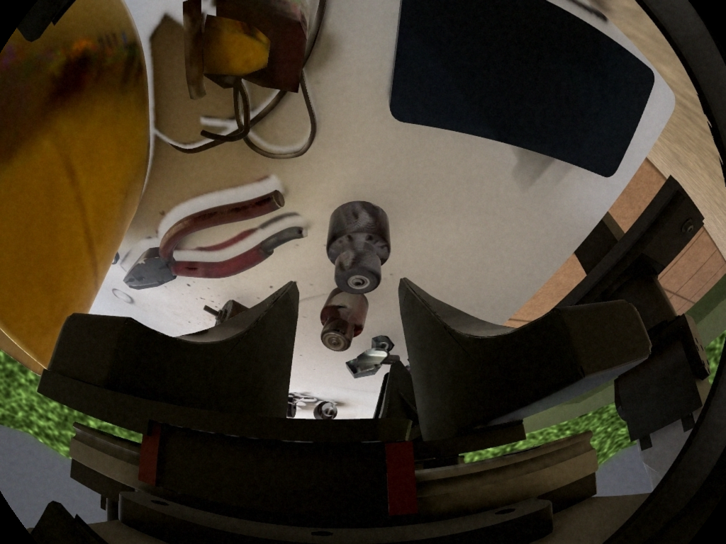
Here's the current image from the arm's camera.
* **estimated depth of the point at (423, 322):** 10 cm
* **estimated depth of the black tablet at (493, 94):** 11 cm
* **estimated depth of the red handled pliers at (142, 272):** 20 cm
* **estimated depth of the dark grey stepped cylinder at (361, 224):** 15 cm
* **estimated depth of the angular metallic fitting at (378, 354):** 28 cm
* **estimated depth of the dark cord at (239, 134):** 13 cm
